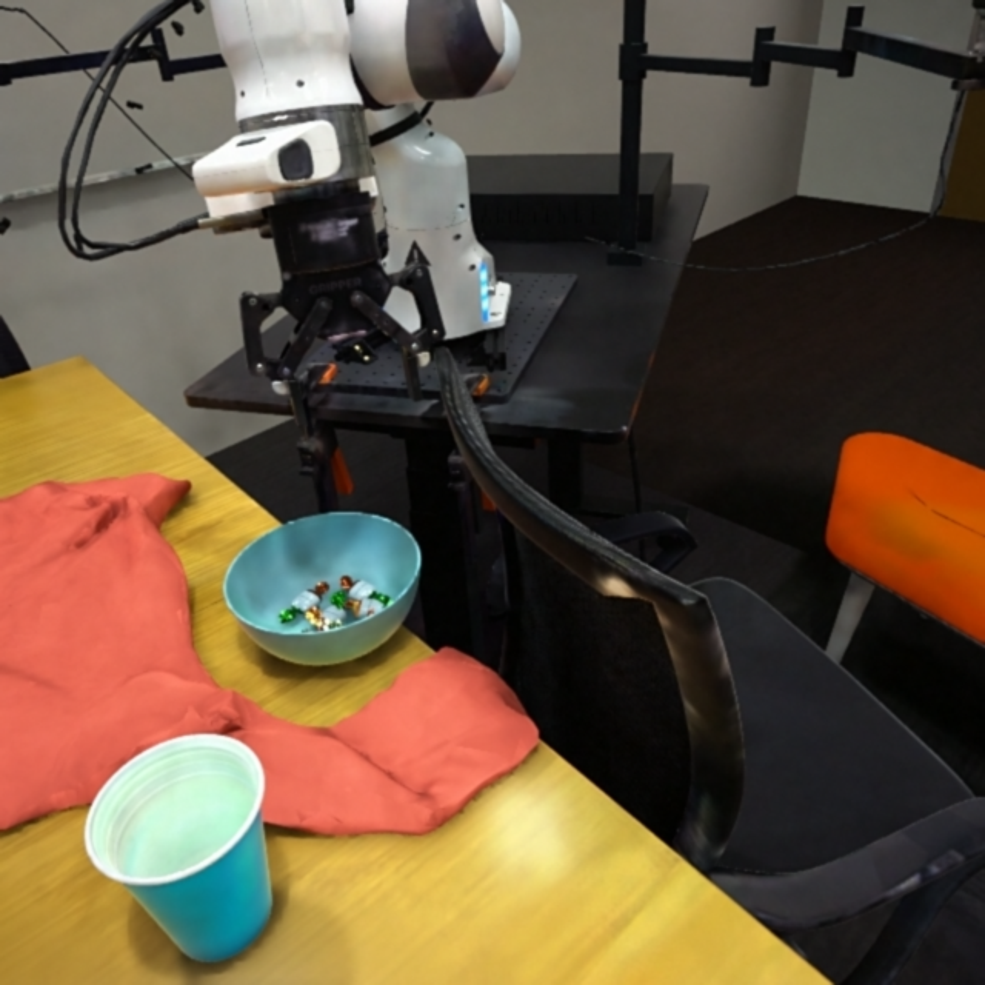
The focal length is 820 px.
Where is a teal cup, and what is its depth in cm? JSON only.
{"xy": [210, 874], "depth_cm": 44.2}
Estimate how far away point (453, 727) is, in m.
0.630
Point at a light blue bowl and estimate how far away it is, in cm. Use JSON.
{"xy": [268, 576], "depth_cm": 76.9}
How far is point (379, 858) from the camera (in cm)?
55.4
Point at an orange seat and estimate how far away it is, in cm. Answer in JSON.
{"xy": [928, 565], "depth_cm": 135.0}
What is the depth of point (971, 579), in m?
1.315
